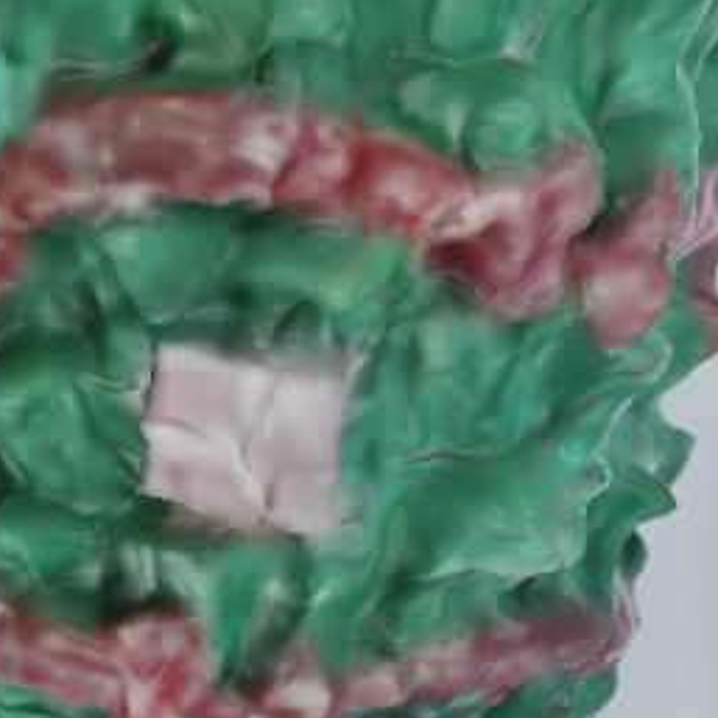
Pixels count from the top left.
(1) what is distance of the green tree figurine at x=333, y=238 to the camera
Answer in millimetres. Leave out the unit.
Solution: 146
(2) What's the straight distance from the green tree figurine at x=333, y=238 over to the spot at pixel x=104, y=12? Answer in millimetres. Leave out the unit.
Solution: 23
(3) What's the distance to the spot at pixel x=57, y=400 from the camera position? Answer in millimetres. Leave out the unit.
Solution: 155
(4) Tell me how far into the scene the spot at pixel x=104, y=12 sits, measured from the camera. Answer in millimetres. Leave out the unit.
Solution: 144
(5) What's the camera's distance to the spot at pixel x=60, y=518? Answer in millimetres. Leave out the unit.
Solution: 161
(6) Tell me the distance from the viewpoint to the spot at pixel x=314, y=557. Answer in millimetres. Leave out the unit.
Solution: 158
